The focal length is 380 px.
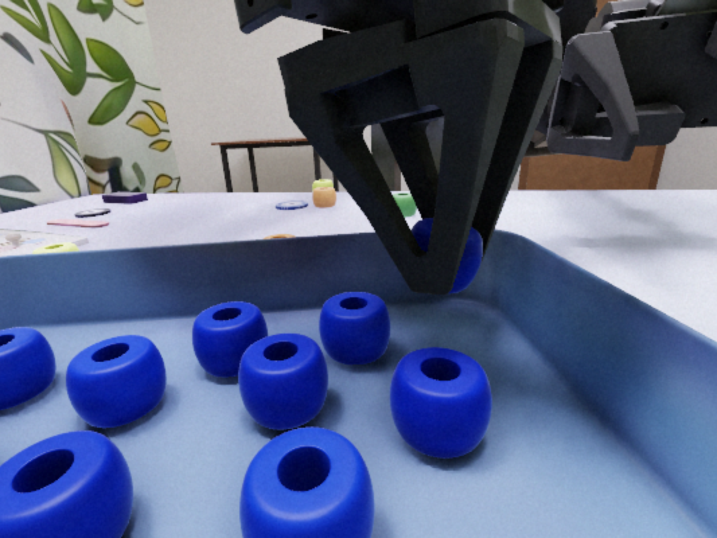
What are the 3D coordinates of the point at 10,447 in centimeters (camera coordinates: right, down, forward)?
(-10.7, 5.5, 11.2)

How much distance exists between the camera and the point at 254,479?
0.247ft

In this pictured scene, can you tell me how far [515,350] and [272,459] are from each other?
108 millimetres

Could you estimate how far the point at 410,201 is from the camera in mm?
373

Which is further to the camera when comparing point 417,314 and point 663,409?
point 417,314

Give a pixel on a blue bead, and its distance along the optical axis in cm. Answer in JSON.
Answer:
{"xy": [136, 383], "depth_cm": 11.6}

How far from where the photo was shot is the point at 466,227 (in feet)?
0.38

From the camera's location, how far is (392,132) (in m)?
0.16

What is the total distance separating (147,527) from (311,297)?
0.12 metres

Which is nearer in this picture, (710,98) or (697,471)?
(697,471)

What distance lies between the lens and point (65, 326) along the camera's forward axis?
18.2cm

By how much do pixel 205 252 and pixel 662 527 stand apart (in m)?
0.18

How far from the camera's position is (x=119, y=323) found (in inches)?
7.24

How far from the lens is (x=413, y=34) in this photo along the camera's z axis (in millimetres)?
95

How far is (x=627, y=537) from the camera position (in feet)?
0.28

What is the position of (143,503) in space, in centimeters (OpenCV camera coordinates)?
(-5.4, 5.9, 9.4)

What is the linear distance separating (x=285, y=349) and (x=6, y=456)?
0.09 metres

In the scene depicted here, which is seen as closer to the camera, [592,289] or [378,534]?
[378,534]
